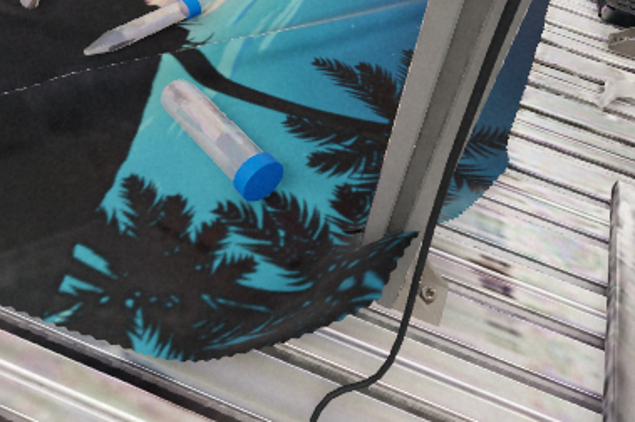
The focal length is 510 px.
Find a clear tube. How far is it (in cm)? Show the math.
Location: (124, 37)
Edges: (84, 53), (186, 6)
Apparent span = √((186 - 84)² + (53 - 6)²) = 112 px
Physical span ≈ 9.2 cm
Depth = focal length × physical span / apparent span = 510 × 9.2 / 112 = 41.9 cm
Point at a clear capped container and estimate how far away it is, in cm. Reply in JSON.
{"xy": [225, 134], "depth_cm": 34.4}
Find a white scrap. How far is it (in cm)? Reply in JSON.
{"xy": [614, 91], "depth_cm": 49.7}
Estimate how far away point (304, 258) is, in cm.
31.6
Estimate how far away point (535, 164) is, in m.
0.42
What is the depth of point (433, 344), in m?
0.32
